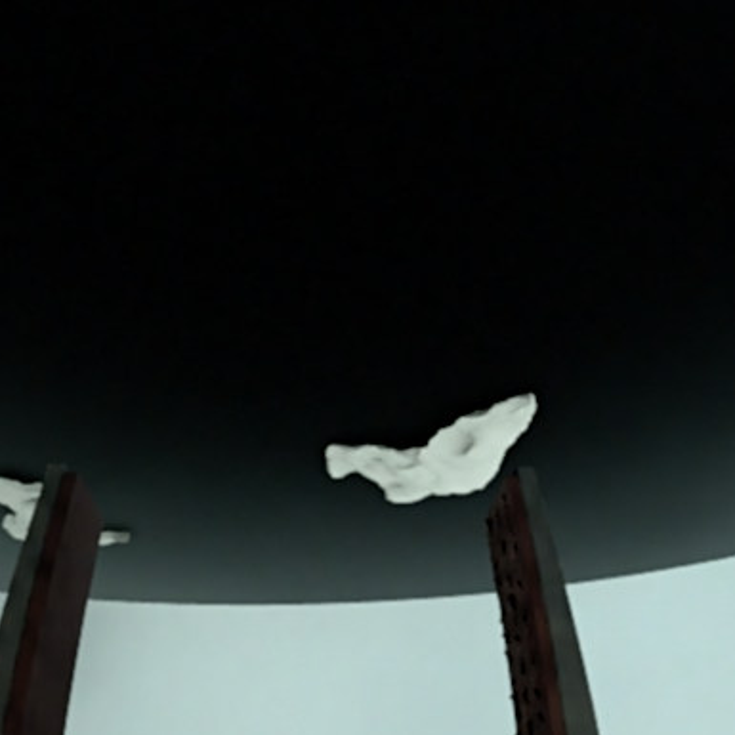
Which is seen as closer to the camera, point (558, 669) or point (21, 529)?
point (558, 669)

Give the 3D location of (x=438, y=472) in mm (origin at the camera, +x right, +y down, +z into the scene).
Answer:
(30, 44, 257)

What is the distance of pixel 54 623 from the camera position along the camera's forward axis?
9.3 centimetres

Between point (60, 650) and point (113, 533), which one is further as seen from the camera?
point (113, 533)

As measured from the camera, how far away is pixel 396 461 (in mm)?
253

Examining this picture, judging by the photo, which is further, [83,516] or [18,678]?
[83,516]

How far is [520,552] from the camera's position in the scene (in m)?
0.105

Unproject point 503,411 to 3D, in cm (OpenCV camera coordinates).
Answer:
(5.0, 1.6, 22.6)

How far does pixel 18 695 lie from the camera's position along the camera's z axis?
0.078 metres

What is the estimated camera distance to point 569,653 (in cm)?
9.0

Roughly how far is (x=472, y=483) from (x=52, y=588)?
19.6 centimetres

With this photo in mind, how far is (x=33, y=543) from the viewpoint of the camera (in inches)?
3.82

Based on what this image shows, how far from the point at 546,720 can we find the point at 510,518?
0.039 metres

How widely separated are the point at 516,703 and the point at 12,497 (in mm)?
301

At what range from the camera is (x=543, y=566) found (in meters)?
0.102

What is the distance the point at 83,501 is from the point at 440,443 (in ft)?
0.513

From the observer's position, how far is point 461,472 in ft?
0.843
